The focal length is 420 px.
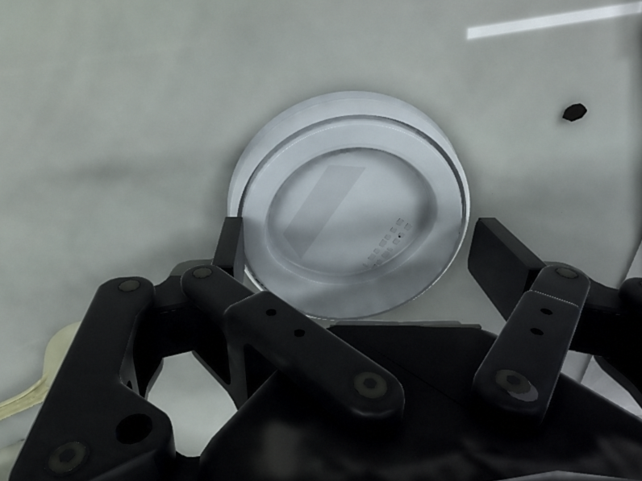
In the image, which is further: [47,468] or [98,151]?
[98,151]

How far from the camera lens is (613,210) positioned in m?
0.19

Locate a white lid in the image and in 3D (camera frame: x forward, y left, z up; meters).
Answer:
[310,184], at (0.158, 0.004, 0.021)

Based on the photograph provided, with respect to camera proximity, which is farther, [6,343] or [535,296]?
[6,343]

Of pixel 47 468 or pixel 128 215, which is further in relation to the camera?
pixel 128 215

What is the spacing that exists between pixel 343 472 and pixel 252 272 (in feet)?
0.39

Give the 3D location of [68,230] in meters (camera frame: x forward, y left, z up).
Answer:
(0.170, 0.107, 0.004)

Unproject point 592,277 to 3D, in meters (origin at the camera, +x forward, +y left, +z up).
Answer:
(0.207, -0.124, -0.017)

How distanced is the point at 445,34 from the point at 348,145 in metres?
0.05

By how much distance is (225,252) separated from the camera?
0.13m

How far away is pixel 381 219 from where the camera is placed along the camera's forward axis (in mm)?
168

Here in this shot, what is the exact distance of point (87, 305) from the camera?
0.19 m

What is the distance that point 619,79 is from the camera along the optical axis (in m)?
0.16

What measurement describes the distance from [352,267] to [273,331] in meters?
0.10

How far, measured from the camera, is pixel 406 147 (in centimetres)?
14.9

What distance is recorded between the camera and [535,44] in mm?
155

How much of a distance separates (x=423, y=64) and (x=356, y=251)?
74 mm

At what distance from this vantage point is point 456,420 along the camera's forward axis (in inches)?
3.03
